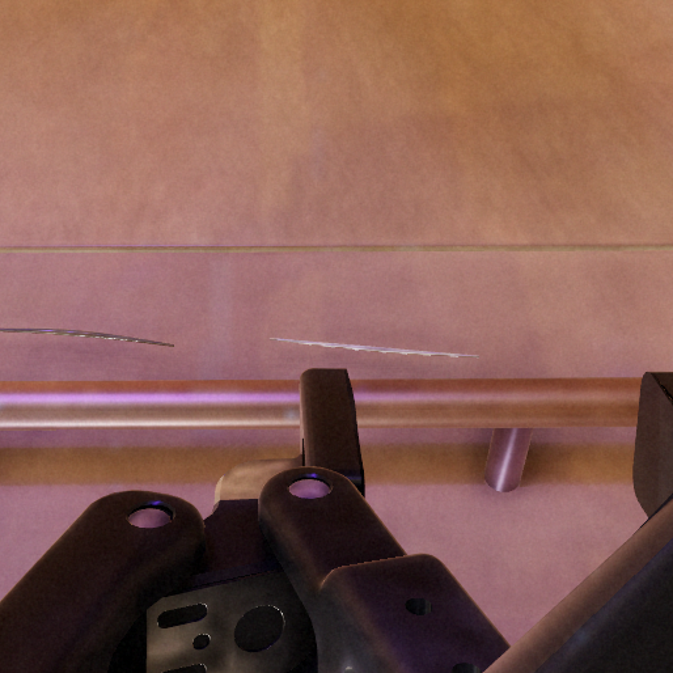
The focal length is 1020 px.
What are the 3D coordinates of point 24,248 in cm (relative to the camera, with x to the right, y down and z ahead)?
(-9.1, -2.6, 29.0)

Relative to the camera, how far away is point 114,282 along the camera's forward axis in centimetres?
28.0

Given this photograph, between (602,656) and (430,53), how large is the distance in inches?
14.02

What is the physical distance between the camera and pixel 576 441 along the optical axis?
9.84 inches

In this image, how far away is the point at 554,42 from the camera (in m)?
0.369

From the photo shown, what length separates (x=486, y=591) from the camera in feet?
0.734

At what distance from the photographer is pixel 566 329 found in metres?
0.274

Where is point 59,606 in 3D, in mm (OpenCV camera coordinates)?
(-27, 26, 99)

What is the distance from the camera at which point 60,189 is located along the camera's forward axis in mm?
306

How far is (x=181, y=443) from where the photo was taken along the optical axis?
245 millimetres

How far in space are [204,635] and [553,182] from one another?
0.230 metres

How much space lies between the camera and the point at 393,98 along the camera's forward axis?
1.124ft

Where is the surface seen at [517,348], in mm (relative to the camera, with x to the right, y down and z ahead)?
(46, 2, 269)

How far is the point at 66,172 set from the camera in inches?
12.27
